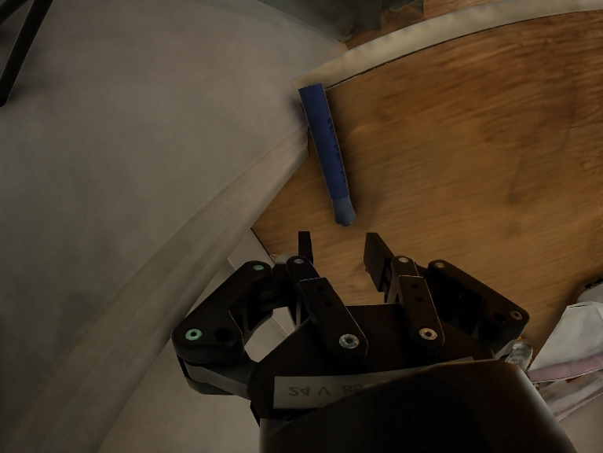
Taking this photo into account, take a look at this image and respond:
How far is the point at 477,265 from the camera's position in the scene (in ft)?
0.750

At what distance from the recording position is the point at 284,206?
255 mm

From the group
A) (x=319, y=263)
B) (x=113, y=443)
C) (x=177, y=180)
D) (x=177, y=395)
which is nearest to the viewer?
(x=177, y=180)

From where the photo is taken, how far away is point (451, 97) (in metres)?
0.160

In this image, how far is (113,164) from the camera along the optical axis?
0.200 feet

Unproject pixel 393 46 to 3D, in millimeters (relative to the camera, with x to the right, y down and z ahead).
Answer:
(67, -130, 157)

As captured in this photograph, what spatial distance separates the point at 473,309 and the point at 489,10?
20.3 cm

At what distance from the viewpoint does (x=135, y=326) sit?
6.2cm

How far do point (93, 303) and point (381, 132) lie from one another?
0.202 m

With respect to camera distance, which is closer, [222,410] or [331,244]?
[222,410]

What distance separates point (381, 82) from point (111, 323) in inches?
8.02

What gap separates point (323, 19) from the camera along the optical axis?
14.63 inches

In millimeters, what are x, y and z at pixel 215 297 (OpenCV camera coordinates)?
(-32, 27, 95)

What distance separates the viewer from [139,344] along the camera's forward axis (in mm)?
63

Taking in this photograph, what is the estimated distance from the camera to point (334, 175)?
20.3 cm

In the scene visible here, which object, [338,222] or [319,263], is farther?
[319,263]

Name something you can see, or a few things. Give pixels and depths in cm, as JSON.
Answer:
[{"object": "blue marker", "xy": [312, 105], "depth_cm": 17.7}]

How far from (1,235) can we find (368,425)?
0.259ft
